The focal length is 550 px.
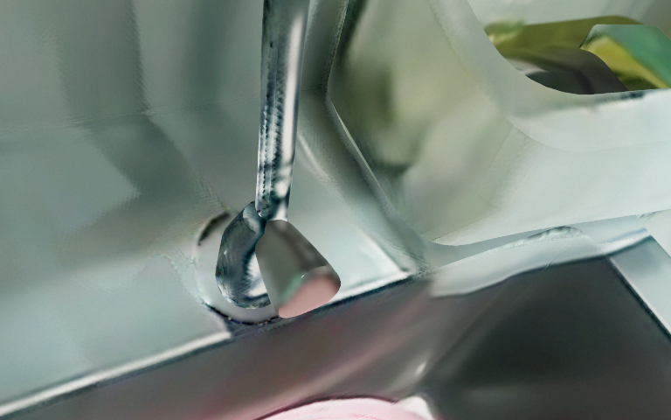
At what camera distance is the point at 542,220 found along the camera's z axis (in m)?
0.295

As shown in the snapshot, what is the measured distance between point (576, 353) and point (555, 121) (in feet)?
0.792

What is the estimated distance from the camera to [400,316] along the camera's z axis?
0.368 m

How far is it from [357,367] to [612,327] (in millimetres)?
182

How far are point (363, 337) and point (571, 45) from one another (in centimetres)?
29.7

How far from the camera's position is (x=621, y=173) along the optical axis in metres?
0.265

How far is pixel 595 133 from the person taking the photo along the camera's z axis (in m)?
0.239

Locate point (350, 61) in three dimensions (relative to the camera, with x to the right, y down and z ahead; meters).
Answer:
(0.009, -0.089, 0.334)

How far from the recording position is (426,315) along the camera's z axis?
39.5cm

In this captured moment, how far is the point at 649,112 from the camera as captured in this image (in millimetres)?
254

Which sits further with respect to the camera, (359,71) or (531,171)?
(359,71)

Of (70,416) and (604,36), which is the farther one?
(604,36)

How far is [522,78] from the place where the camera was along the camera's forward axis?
23.7 centimetres

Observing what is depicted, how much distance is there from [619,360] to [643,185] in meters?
0.152

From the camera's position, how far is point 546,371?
439mm

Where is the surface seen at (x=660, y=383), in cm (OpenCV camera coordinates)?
(20.7, 11.1, 35.3)

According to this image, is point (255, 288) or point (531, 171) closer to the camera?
point (531, 171)
